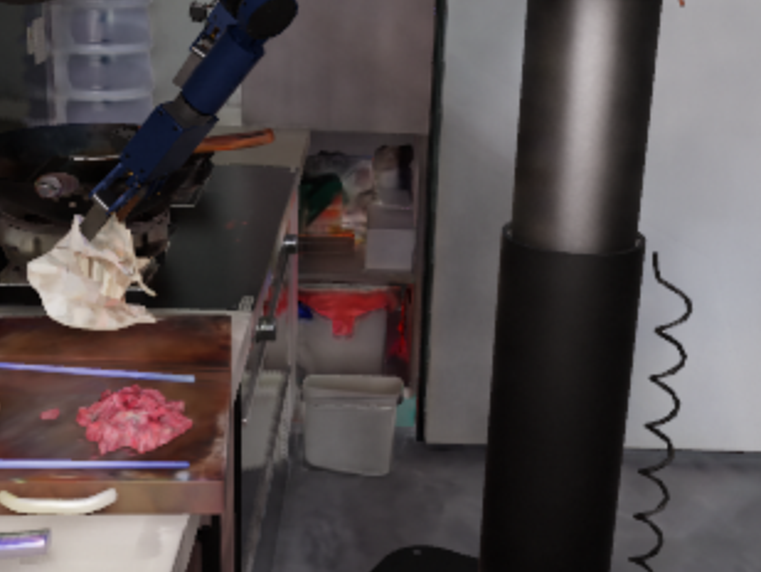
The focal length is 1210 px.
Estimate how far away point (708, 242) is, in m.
2.830
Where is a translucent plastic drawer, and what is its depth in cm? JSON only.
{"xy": [129, 30], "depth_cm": 259.6}
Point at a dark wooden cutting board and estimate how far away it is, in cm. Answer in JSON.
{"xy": [70, 486], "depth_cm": 110.9}
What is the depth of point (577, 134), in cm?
124.0
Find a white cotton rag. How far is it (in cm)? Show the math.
Location: (75, 282)
Endpoints: (77, 214), (100, 330)
Apparent span = sqrt((100 - 77)^2 + (330 - 214)^2) = 118 px
Physical span: about 14.5 cm
Depth = focal length * physical span / apparent span = 1210 * 14.5 / 118 = 148.7 cm
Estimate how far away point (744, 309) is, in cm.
288.2
